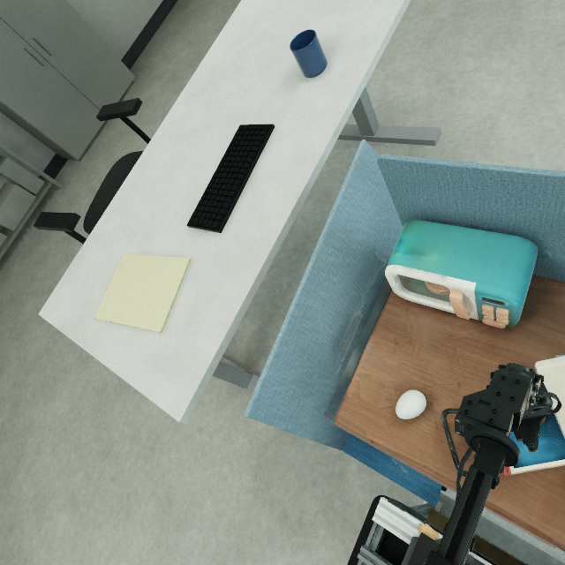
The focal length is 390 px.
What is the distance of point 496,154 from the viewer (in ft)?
5.166

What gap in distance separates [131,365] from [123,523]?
1076 mm

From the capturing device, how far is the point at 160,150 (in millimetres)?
1368

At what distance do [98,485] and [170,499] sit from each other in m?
0.435

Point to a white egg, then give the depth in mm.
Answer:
(415, 403), 670 mm

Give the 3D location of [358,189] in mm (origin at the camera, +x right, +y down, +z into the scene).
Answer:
(163, -199, 837)

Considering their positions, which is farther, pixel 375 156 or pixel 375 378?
pixel 375 156

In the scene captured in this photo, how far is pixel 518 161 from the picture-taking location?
1.518 metres

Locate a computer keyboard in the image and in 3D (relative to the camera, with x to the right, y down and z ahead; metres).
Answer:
[240,158], at (-0.119, -0.352, 1.112)

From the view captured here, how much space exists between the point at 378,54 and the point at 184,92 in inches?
29.38

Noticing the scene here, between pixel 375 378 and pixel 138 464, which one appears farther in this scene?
pixel 138 464

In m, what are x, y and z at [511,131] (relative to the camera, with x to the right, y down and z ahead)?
(0.927, -0.613, 1.587)

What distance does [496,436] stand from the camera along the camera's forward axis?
0.368 metres

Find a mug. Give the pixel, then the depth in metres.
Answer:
[309,65], 1.106 metres

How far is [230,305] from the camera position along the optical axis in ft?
3.037

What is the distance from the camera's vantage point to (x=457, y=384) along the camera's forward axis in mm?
690

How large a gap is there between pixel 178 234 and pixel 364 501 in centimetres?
103.0

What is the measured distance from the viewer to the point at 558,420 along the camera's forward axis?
52.5 cm

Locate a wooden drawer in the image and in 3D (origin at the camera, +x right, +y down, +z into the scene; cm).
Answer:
(539, 466), at (34.6, 24.7, 52.7)

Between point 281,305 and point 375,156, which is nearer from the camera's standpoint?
point 375,156

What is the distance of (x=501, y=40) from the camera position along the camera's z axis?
1.802 m
